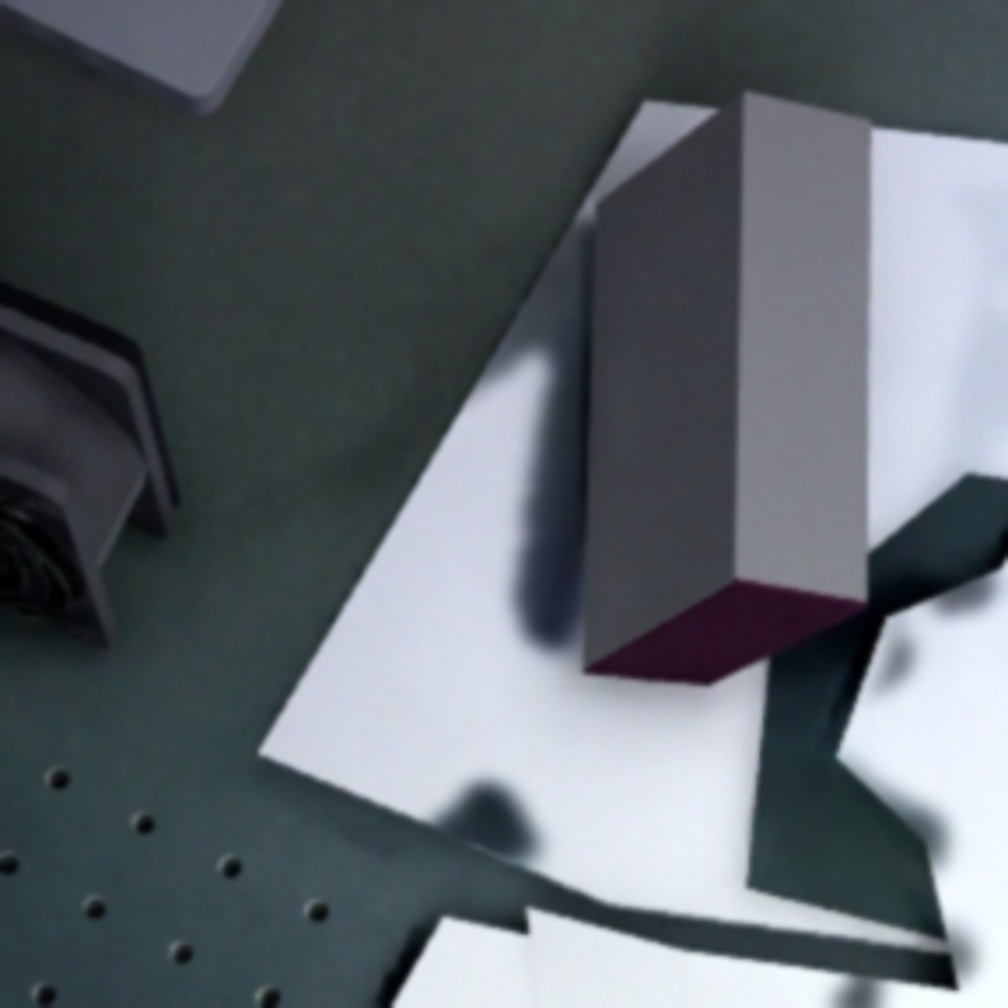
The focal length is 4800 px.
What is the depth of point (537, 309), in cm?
126.4
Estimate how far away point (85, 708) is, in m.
1.23
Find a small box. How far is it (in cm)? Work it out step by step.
Location: (736, 369)
Edges: (723, 678), (740, 94)
Size in pixels = sqrt((740 - 723)^2 + (678 - 94)^2) = 584 px
True size: about 14.7 cm
Depth = focal length * true size / size in pixels = 4800 * 14.7 / 584 = 120.8 cm
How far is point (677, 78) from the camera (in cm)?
129.3
